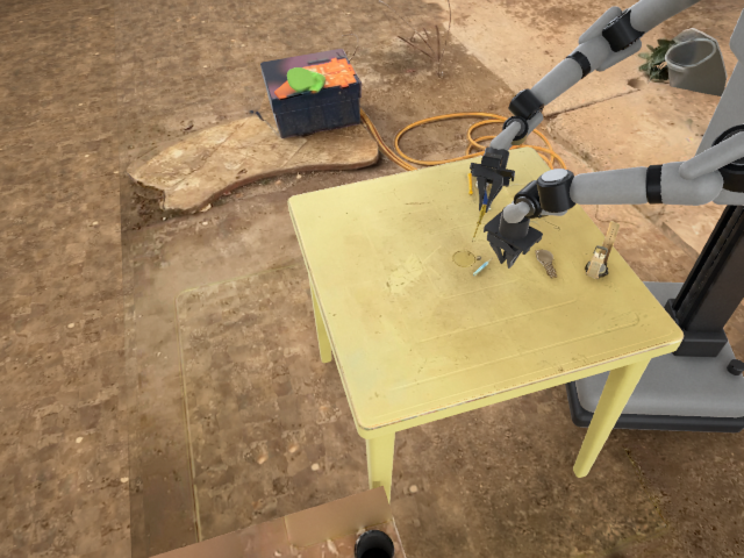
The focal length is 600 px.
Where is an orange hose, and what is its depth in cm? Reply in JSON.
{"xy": [423, 162], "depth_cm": 267.2}
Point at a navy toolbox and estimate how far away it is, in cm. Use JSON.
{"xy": [314, 107], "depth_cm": 274.1}
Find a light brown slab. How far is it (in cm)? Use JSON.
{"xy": [177, 165], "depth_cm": 267.0}
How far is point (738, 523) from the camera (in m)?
1.612
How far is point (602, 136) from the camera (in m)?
2.718
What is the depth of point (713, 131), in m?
1.328
